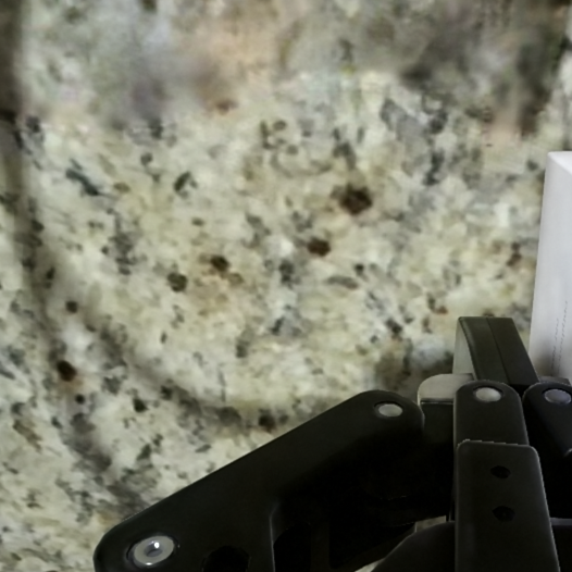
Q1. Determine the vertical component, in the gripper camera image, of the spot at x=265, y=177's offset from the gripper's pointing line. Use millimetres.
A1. up 41

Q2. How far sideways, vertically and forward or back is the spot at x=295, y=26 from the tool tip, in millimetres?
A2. left 44, up 73, forward 10

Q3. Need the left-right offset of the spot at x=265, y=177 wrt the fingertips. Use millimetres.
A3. left 52

